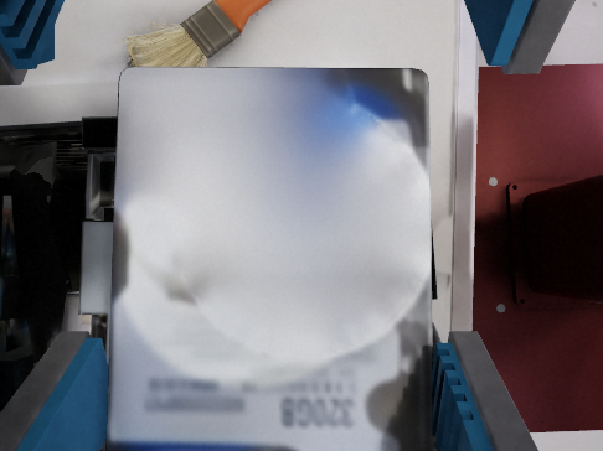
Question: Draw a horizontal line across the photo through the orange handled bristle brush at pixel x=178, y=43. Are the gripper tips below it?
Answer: yes

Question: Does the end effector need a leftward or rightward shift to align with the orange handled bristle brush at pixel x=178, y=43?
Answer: left

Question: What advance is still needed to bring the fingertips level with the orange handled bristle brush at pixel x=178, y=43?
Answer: roughly 21 centimetres

